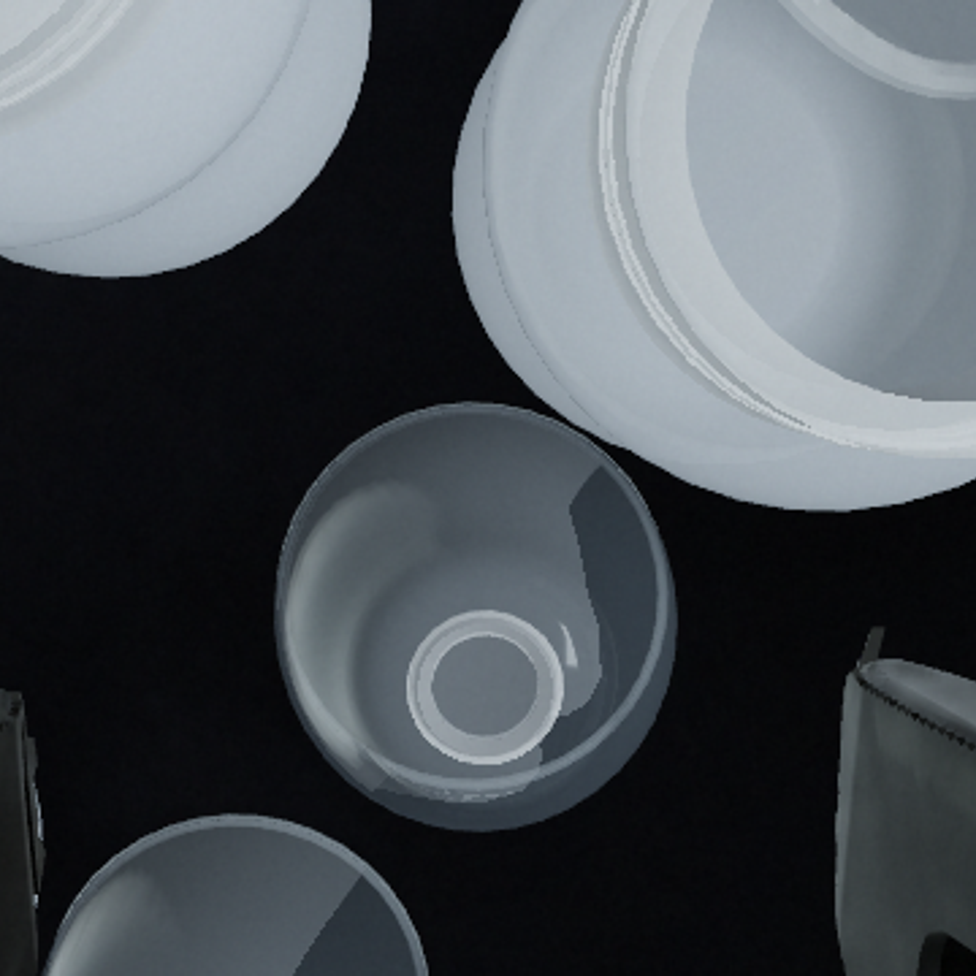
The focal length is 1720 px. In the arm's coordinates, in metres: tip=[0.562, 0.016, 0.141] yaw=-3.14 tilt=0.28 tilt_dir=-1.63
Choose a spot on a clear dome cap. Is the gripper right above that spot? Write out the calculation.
Clear dome cap: at (521, 530)
Going straight down, the gripper lands at: (437, 611)
Error right in the image ≈ 0.008 m
Error up in the image ≈ 0.007 m
Image right, in the arm's axes = (cos(yaw), sin(yaw)) = (cos(-3.14), sin(-3.14)) = (-1.000, -0.002)
Image up, in the arm's axes = (-sin(yaw), cos(yaw)) = (0.002, -1.000)
Move = error right × image right + error up × image up = 0.008 × (-1.000, -0.002) + 0.007 × (0.002, -1.000) = (-0.008, -0.007) m
Target = tip + move = (0.562, 0.016) + (-0.008, -0.007) = (0.554, 0.009) m
Length of the move = √((-0.008)² + (-0.007)²) = 0.011 m
Lined up (within 0.02 m)? 0.011 < 0.02, so yes
